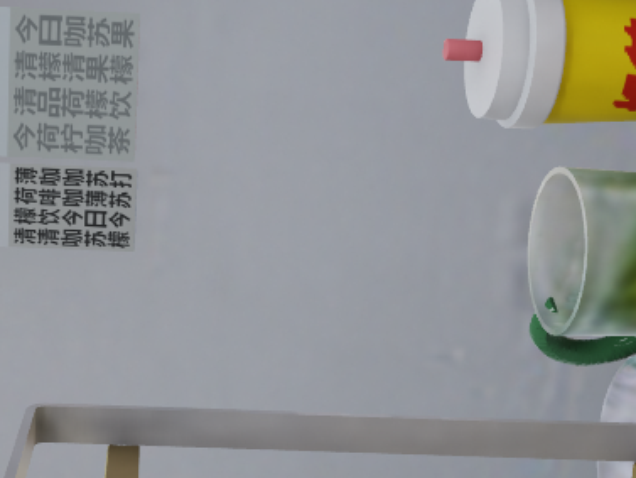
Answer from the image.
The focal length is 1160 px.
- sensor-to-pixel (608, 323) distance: 65.1 cm
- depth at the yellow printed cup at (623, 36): 63.3 cm
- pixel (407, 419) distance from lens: 38.8 cm
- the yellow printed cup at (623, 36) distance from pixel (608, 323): 15.3 cm
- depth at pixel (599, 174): 65.8 cm
